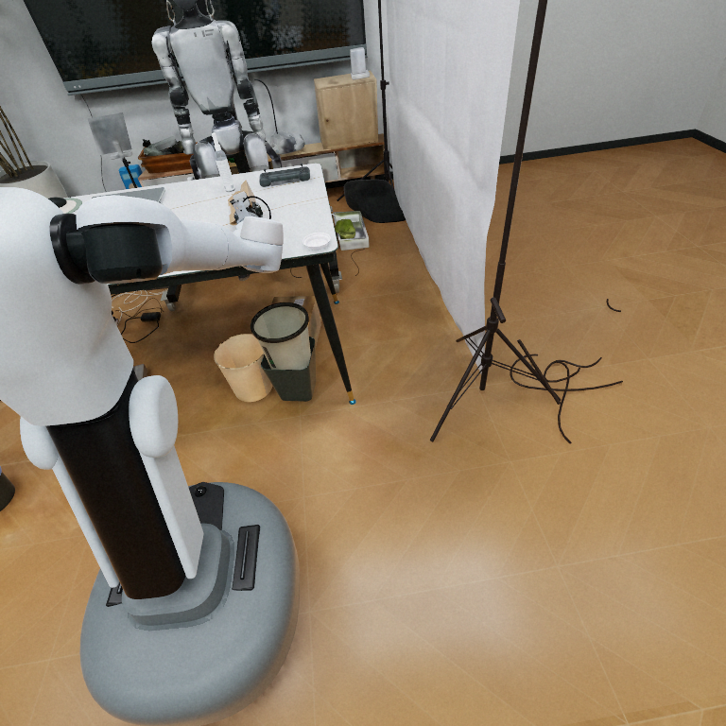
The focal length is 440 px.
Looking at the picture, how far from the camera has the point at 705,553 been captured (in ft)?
4.524

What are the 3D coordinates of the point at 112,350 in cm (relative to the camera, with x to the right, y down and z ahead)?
(-46.4, -2.4, 81.3)

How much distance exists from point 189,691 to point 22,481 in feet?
4.228

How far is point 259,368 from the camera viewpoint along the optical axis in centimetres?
187.3

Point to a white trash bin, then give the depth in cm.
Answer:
[297, 346], 173.3 cm

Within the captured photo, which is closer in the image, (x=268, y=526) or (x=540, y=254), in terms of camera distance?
(x=268, y=526)

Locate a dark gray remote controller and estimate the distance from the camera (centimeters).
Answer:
(266,181), 179.2 centimeters

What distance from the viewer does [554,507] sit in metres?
1.527

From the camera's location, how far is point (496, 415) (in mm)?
1827

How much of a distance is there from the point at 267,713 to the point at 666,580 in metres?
1.223

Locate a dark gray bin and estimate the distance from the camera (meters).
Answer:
[302,385], 1.866 meters

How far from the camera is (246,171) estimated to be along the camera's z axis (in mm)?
2749

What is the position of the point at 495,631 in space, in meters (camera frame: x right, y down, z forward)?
(0.386, 0.781, 1.277)

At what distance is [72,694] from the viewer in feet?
4.121

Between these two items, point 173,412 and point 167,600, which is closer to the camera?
point 173,412

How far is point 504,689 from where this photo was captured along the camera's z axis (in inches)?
46.46

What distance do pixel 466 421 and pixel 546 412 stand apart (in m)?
0.333

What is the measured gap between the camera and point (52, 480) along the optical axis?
5.851 ft

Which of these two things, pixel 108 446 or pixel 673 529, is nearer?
pixel 108 446

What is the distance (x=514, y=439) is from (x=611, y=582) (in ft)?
1.850
